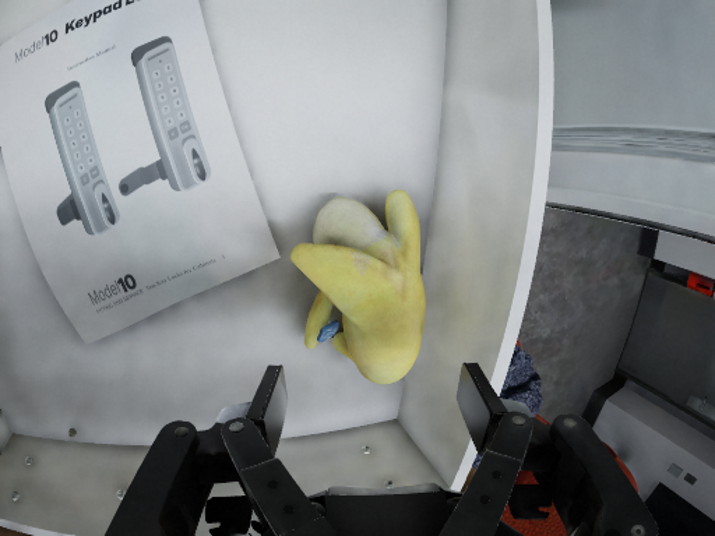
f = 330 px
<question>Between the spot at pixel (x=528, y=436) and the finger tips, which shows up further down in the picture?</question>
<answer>the spot at pixel (x=528, y=436)</answer>
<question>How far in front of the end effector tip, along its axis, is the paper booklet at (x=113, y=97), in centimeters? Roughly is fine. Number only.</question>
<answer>3</answer>
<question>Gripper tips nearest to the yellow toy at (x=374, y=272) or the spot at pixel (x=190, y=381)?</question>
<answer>yellow toy at (x=374, y=272)</answer>
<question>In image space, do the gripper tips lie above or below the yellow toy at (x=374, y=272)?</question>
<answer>below</answer>
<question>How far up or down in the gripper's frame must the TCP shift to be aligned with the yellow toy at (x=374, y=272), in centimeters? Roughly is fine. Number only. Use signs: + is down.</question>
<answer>-4</answer>
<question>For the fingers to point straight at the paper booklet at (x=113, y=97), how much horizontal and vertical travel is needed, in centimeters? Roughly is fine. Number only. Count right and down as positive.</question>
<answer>(-15, -14)</answer>
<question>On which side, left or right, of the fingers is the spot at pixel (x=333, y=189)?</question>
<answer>left</answer>
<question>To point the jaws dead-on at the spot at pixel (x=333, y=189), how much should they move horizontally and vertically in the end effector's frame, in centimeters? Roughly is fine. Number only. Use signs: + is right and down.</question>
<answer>(-2, -8)</answer>
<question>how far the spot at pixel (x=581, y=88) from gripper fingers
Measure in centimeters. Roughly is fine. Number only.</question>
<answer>28</answer>
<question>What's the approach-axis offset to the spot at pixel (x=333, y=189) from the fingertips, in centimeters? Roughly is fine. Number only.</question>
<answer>8</answer>
